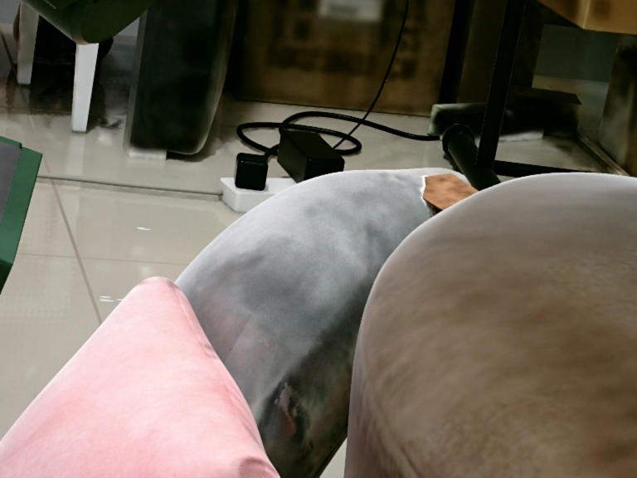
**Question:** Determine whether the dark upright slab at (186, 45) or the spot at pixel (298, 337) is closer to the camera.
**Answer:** spot at pixel (298, 337)

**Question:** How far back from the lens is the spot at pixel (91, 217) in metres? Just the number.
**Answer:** 2.26

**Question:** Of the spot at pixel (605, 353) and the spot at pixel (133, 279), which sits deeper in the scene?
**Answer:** spot at pixel (133, 279)

